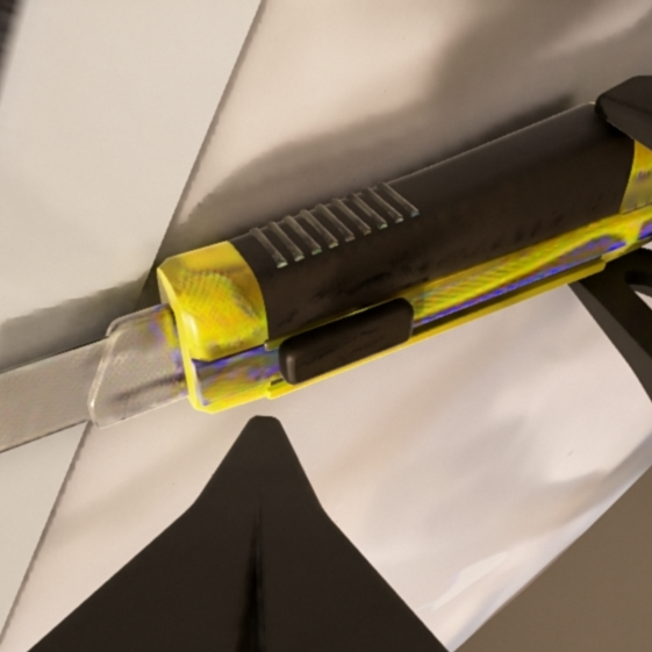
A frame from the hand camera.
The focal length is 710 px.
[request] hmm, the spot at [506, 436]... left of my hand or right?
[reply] That's right.
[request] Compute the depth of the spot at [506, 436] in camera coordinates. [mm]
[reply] Its depth is about 239 millimeters.
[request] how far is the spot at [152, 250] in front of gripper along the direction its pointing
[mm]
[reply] 22 millimeters forward.
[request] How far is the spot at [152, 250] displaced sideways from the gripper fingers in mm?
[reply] Estimate: 20 millimeters left.
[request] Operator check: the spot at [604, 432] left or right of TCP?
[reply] Pretty sure it's right.
